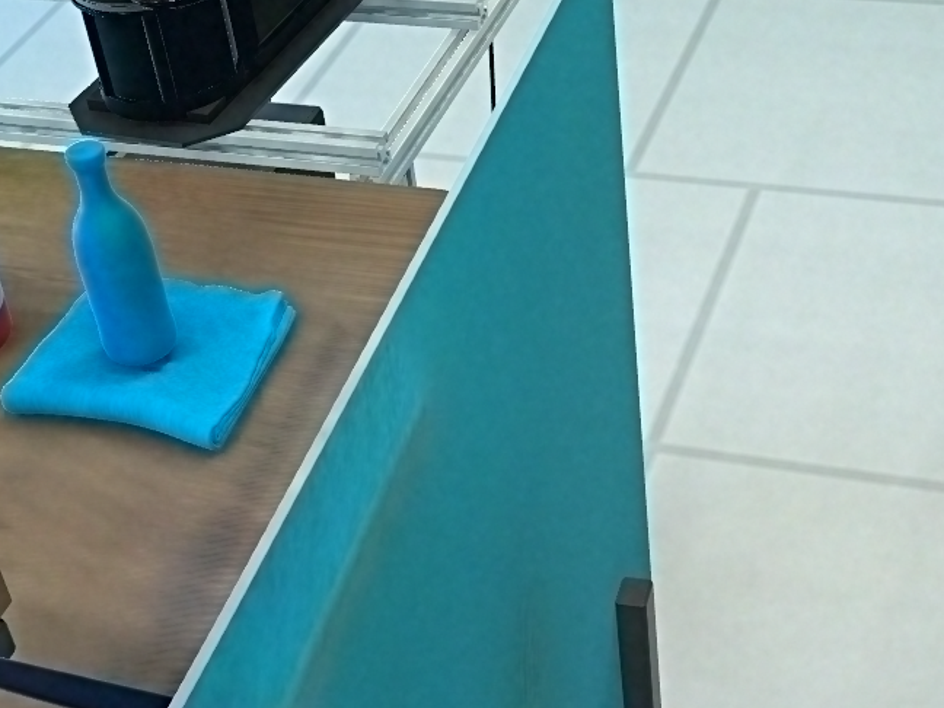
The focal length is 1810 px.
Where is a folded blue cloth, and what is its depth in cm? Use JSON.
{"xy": [219, 322], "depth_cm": 85.8}
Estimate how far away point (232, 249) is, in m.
0.92
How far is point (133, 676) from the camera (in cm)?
70.5
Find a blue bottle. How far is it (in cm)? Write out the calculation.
Pixel: (117, 295)
Opposite edges: (79, 141), (149, 362)
Span in pixels = sqrt((149 - 79)**2 + (362 - 141)**2) = 232 px
Physical span ~ 10.8 cm
Distance from the camera = focal length * physical span / span in pixels = 1810 * 10.8 / 232 = 84.3 cm
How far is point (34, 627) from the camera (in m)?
0.73
